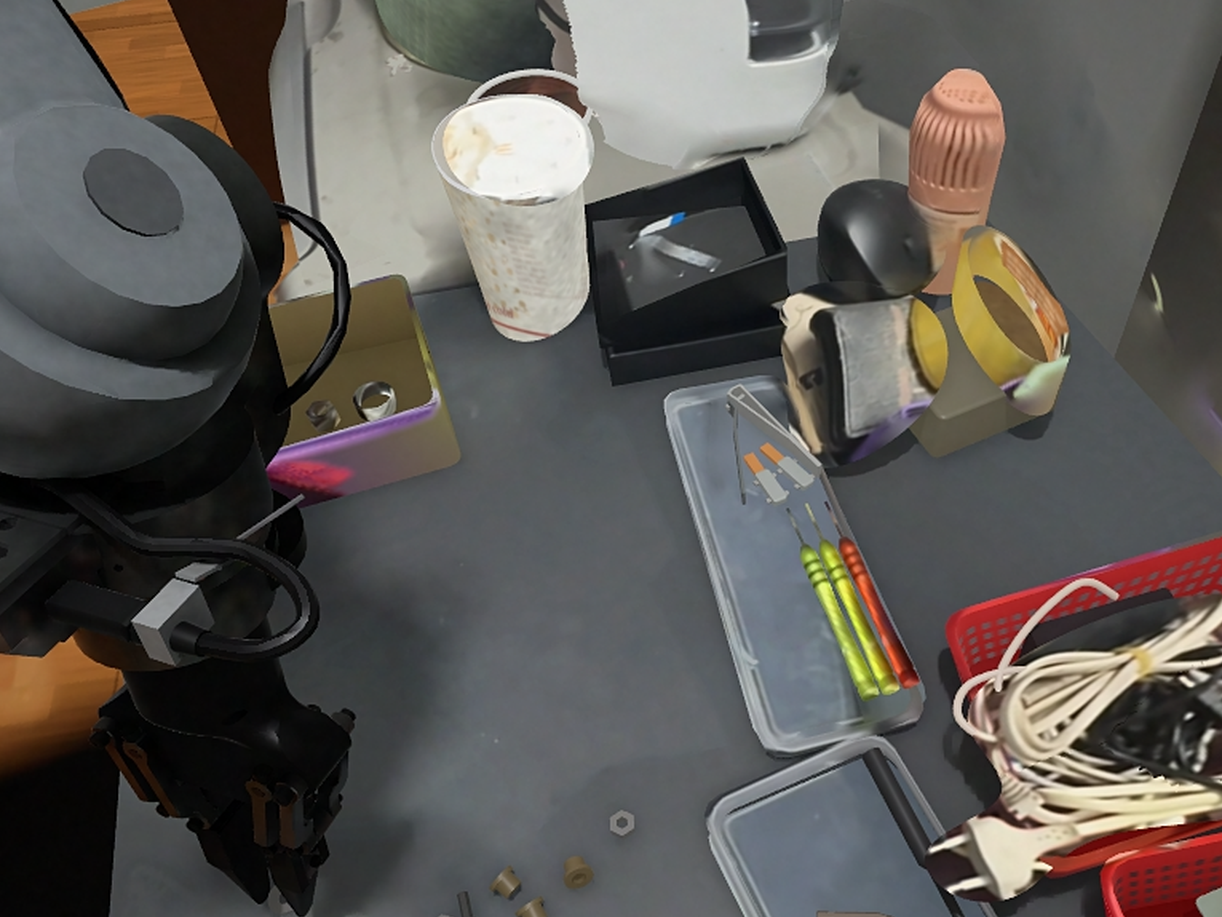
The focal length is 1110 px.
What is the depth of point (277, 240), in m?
0.324
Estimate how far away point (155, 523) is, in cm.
30.1
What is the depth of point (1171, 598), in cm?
53.6
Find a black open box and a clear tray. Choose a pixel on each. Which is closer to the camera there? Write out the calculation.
Black open box: pixel (644, 242), depth ~ 73.8 cm
Clear tray: pixel (804, 845), depth ~ 51.8 cm
Compare the depths: 51.8 < 73.8
Closer: clear tray
